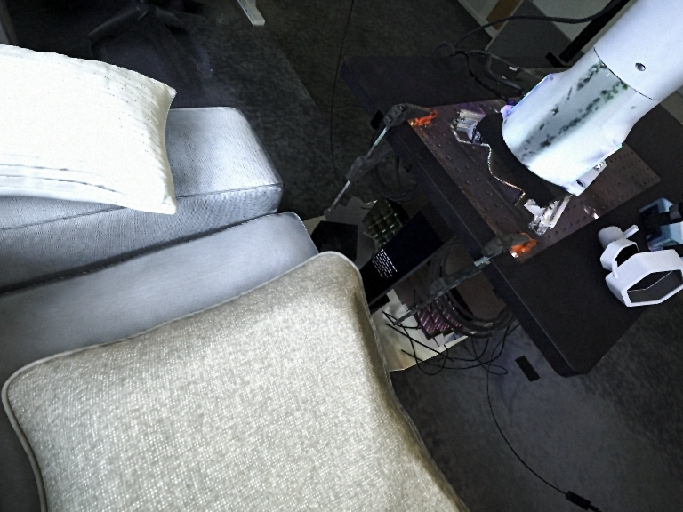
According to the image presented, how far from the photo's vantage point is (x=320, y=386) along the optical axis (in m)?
0.459

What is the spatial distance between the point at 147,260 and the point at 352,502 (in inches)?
21.66

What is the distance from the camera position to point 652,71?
40.9 cm

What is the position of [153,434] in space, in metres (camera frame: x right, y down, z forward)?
(-0.206, 0.194, 0.366)

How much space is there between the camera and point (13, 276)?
55.8 cm

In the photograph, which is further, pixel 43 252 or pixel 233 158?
pixel 233 158

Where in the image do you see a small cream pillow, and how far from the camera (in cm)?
(103, 136), 49.2 cm

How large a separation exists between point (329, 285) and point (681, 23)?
499 mm

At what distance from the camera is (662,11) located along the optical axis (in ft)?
1.251

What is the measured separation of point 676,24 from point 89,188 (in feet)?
2.472

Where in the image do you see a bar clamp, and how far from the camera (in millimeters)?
(373,156), 598 millimeters

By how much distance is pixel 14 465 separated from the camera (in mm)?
446

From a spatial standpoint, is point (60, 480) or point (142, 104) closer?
point (60, 480)

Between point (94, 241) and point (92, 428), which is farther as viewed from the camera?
point (94, 241)

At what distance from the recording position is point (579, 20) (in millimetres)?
457

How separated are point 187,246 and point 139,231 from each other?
3.76 inches

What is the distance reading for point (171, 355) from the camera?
41.3 cm

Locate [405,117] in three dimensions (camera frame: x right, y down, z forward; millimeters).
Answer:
(93, -206, 515)

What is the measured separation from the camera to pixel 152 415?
37.2 cm
